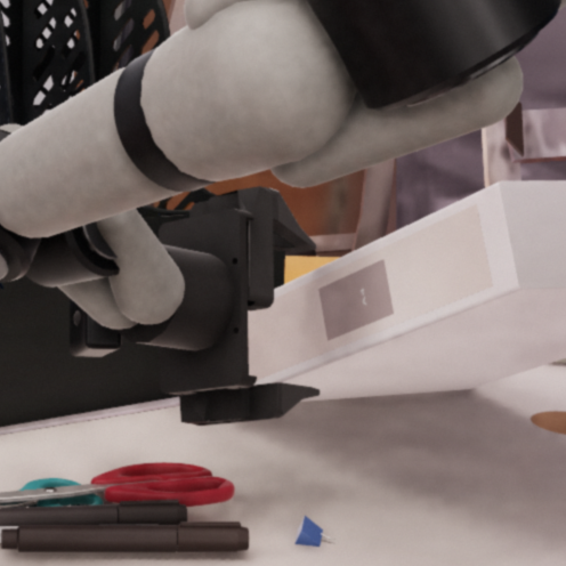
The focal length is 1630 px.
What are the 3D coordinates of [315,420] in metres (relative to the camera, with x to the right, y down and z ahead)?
(0.023, 0.099, 1.168)

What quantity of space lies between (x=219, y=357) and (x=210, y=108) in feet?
0.98

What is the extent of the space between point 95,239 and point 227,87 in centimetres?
22.5

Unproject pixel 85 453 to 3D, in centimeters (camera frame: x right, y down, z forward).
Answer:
(-13.0, 11.2, 106.2)

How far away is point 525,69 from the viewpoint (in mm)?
2684

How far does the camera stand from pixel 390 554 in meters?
0.94

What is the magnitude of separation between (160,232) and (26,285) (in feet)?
0.51

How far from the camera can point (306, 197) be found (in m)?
2.39

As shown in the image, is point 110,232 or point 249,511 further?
point 249,511

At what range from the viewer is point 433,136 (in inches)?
25.91

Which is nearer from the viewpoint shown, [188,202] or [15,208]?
[15,208]

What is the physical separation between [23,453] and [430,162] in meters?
1.73

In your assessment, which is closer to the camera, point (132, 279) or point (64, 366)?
point (132, 279)

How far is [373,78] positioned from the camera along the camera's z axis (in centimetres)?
63.3

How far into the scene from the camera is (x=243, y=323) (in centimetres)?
91.9

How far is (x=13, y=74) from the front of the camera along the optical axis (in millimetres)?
1337

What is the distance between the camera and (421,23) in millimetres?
612
